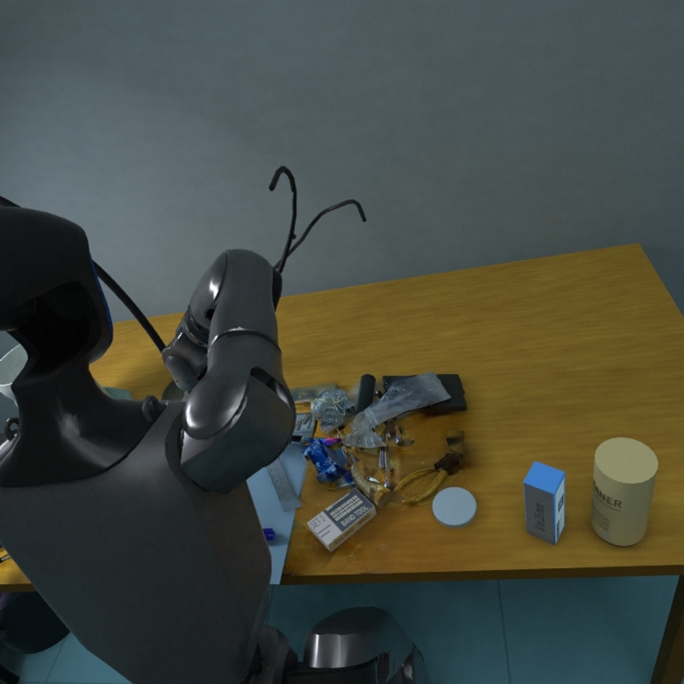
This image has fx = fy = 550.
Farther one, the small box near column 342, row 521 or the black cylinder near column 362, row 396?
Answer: black cylinder
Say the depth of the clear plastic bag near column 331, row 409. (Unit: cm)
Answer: 88
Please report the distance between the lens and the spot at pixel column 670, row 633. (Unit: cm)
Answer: 93
